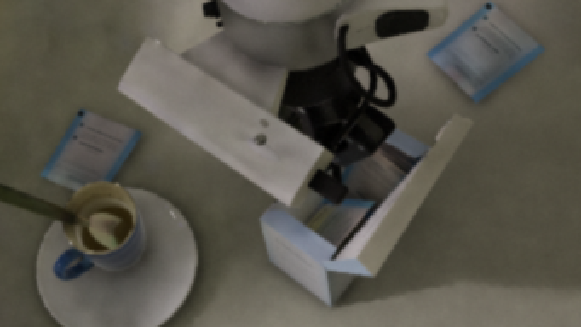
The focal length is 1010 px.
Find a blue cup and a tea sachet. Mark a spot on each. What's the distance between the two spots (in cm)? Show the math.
Blue cup: pixel (94, 193), depth ≈ 83.9 cm
Tea sachet: pixel (481, 53), depth ≈ 90.4 cm
Difference across the image ≈ 36.3 cm
Depth difference = 90.4 - 83.9 = 6.5 cm
Distance = √(difference across the image² + depth difference²) = √(36.3² + 6.5²) = 36.9 cm
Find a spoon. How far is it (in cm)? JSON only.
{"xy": [104, 230], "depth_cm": 85.3}
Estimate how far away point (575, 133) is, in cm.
86.7
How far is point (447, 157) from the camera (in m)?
0.712
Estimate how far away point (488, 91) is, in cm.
89.1
